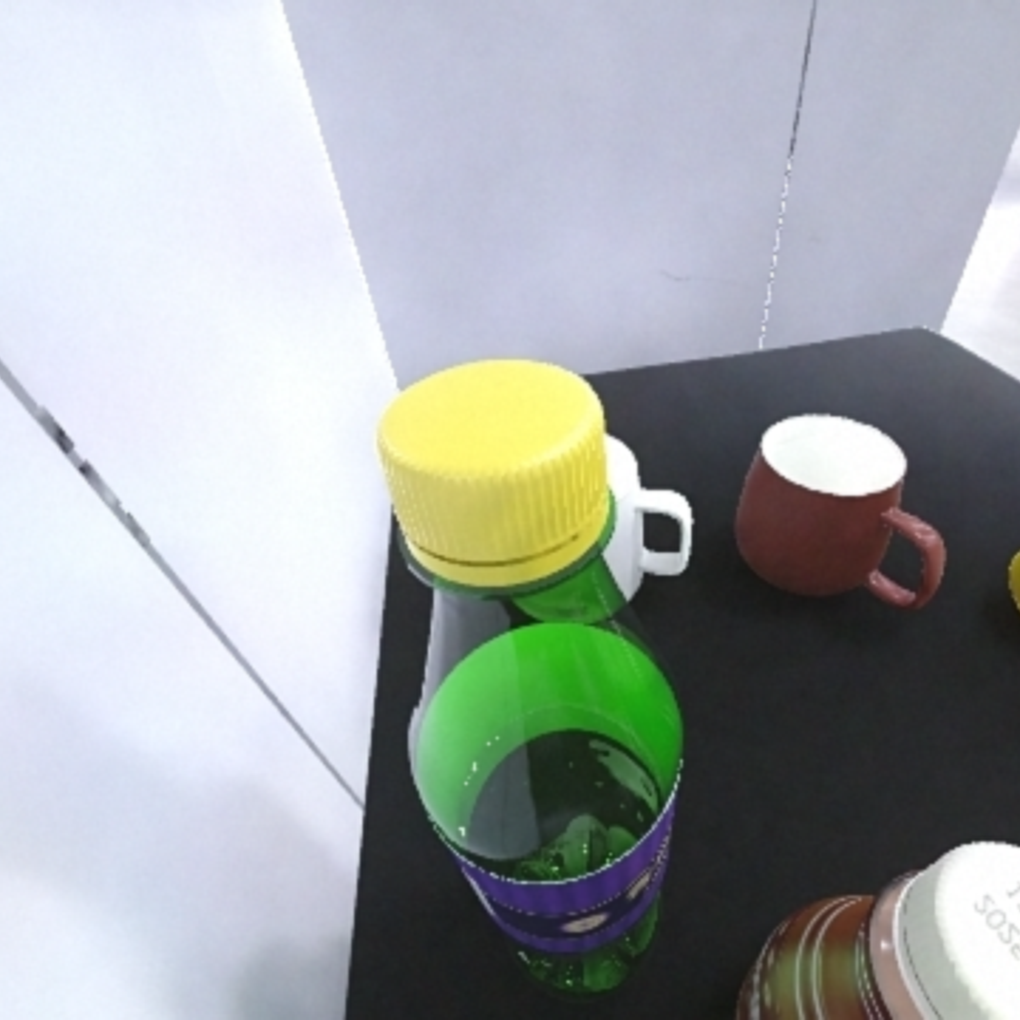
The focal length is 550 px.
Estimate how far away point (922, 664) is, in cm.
31.3
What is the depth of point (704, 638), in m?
0.333
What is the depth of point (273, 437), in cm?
24.1
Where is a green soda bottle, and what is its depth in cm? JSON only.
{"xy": [505, 766], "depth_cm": 9.3}
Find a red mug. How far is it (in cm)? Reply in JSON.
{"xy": [789, 511], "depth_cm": 31.1}
